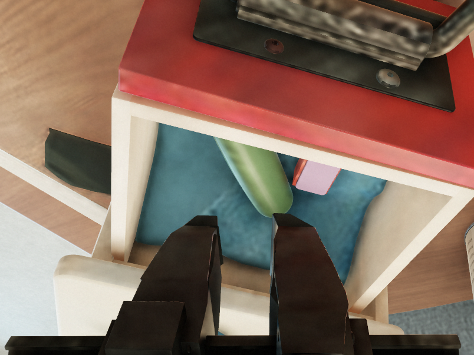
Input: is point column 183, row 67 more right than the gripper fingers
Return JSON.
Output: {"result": false}
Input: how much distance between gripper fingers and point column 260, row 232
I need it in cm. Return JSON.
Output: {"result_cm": 8.9}
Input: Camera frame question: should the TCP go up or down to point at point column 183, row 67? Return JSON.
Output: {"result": "up"}
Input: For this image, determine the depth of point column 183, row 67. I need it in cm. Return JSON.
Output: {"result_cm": 14.3}
